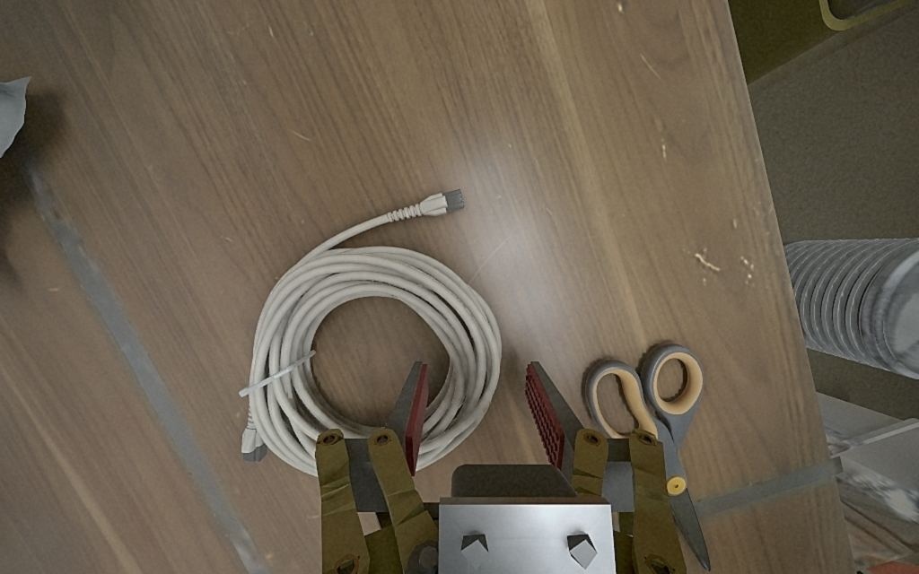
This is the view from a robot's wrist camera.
**Project the fingertip-to-grey scissors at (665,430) vector onto the approach axis: how long is it, in centimetres? Answer in JSON.**
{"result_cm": 1.6}

**Suppose you drive the end effector forward by 10 centimetres. Would you still come up short of the spot at (409,108)? Answer in JSON.**
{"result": false}

**Tell the distance of the fingers tips to the spot at (227,543). Give it in centimetres. Answer in JSON.**
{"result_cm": 25.9}

**Which way, and how far, should the hand shift sideways to be centered on the grey scissors, in centimetres? Answer in JSON. Positive means right.**
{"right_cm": 13.7}

**I need to line up with the spot at (409,108). How far sideways, in centimetres? Answer in JSON. Count right as positive.**
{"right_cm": -4.3}

**Tell me the up/down offset of the grey scissors relative to the end effector's line of sight in the wrist image. Give it in centimetres. Answer in JSON. Count up as positive.**
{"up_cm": -5.3}

**how much do we shift the wrist sideways to center the fingers on the spot at (783,505)
Give it in centimetres. Answer in JSON. Count right as positive.**
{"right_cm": 24.7}

